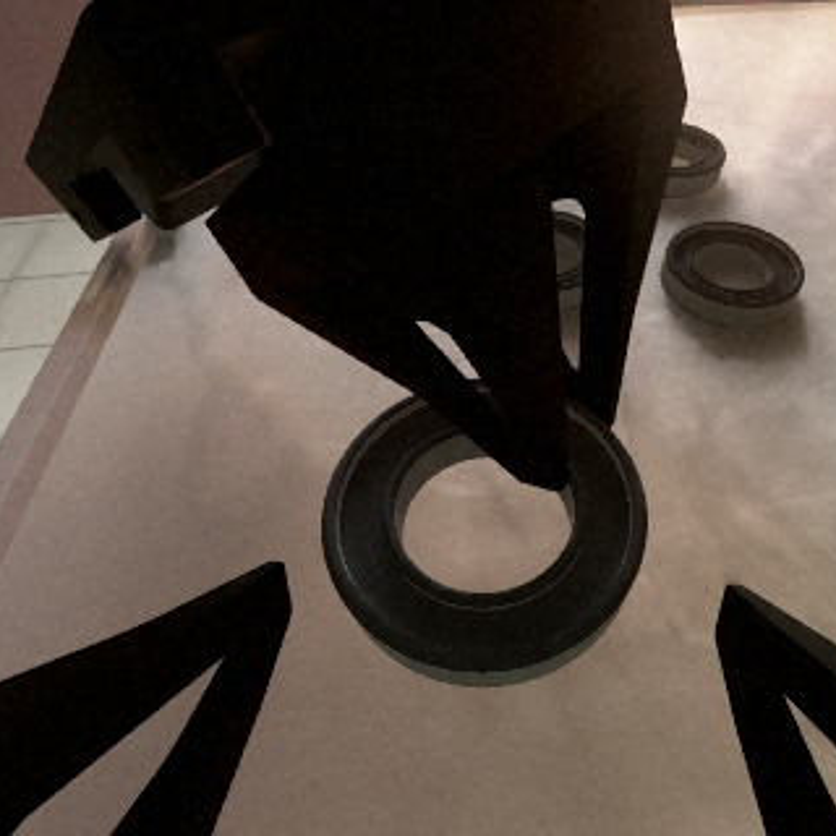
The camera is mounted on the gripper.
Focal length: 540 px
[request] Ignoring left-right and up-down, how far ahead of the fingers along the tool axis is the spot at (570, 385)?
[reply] 0.042 metres.
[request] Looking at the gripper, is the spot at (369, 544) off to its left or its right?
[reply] Left.
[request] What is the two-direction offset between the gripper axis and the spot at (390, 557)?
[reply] Left: 0.025 metres, up: 0.002 metres.
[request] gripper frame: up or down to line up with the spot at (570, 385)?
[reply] Up.
